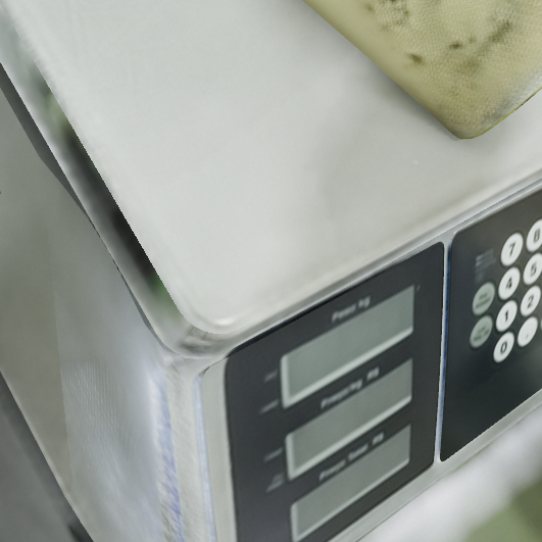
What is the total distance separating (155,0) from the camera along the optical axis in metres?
0.324

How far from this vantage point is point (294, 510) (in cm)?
38.1

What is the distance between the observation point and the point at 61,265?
33.6cm

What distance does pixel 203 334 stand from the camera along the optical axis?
11.16 inches

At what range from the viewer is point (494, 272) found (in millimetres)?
406

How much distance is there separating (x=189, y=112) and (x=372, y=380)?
0.140 metres

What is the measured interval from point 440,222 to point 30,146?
0.494ft

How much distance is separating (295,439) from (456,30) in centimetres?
17.0

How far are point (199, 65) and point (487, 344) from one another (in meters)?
0.200

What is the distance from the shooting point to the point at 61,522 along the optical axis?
0.416m

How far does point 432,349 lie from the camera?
1.308ft

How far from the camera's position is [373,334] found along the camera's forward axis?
36.7 centimetres

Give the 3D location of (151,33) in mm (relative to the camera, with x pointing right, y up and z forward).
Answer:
(-42, 85, 318)

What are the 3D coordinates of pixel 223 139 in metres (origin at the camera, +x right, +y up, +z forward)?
(-0.016, 0.046, 0.312)
